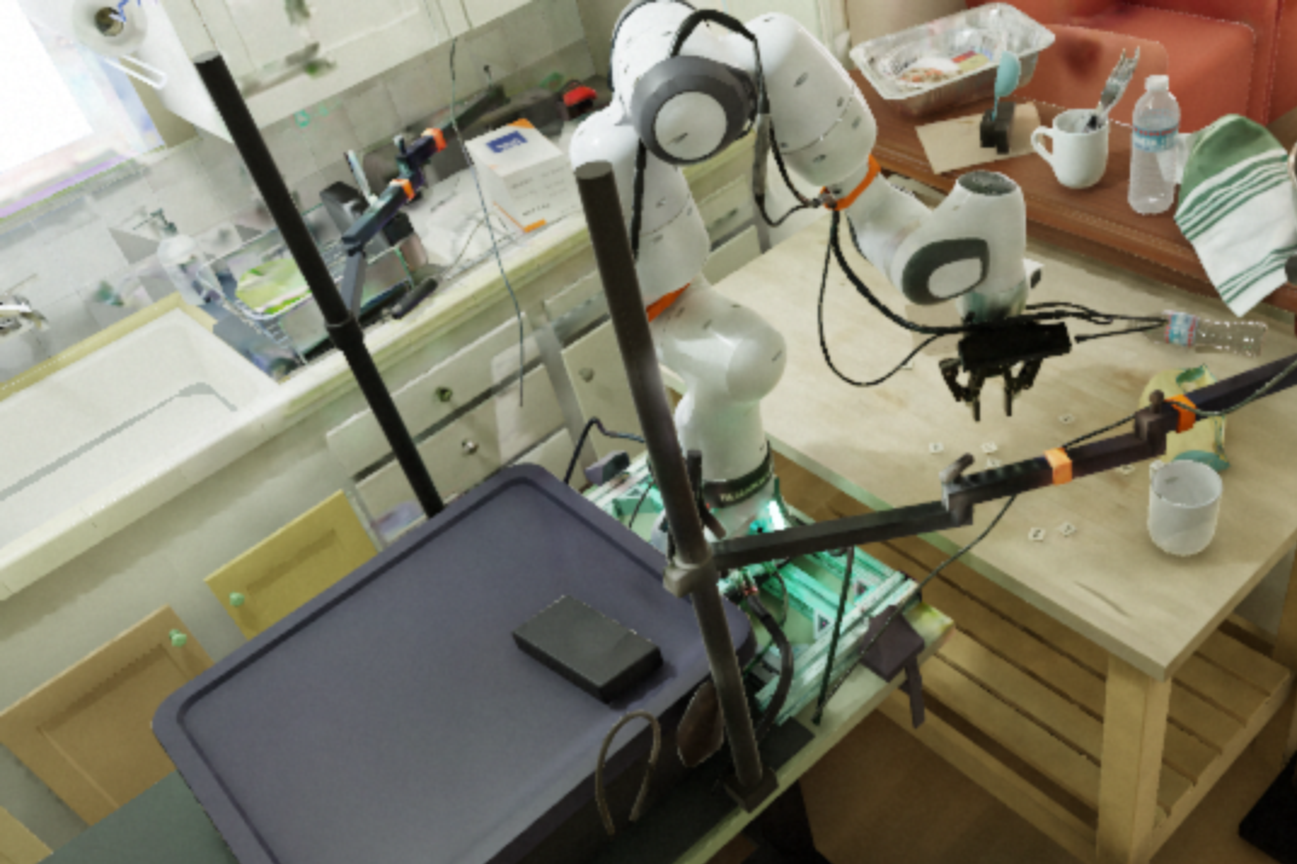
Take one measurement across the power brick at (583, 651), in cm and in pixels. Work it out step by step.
Physical size ≈ 8.2 cm
Edge pixels: (566, 679), (606, 617)
Size in pixels = sqrt((606 - 566)^2 + (679 - 617)^2) = 74 px
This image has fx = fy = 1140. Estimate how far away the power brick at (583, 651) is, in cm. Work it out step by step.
Depth = focal length * physical size / size in pixels = 1140 * 8.2 / 74 = 126.3 cm
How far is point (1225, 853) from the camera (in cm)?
209.2
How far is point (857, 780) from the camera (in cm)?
232.4
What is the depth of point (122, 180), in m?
2.21
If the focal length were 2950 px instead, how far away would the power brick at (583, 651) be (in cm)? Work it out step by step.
Depth = focal length * physical size / size in pixels = 2950 * 8.2 / 74 = 326.9 cm
